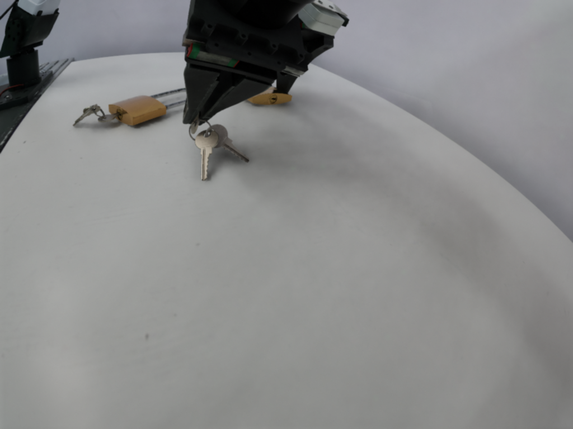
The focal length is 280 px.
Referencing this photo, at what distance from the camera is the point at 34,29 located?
22.3 cm

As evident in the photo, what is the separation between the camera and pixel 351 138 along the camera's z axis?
0.326 meters

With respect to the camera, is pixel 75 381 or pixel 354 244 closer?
pixel 75 381

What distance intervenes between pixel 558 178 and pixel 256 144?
52.5 centimetres

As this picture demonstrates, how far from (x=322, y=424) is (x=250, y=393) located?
0.033 meters

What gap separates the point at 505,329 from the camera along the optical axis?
0.141m

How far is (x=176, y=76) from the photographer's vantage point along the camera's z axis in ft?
1.357

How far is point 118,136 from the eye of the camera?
226 millimetres

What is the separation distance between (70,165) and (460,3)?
713mm

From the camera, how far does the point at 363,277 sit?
15.8 cm

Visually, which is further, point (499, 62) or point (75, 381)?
point (499, 62)

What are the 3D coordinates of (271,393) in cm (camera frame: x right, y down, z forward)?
(-0.6, 7.4, 9.8)

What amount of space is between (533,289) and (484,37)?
495 millimetres

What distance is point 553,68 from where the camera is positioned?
0.904 ft

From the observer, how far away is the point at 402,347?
0.410 feet

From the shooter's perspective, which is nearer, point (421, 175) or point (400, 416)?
point (400, 416)

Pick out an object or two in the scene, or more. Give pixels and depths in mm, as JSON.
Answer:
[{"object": "brass padlock", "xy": [136, 106], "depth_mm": 245}]

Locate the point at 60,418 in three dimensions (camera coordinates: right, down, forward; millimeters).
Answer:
(-90, 81, 62)
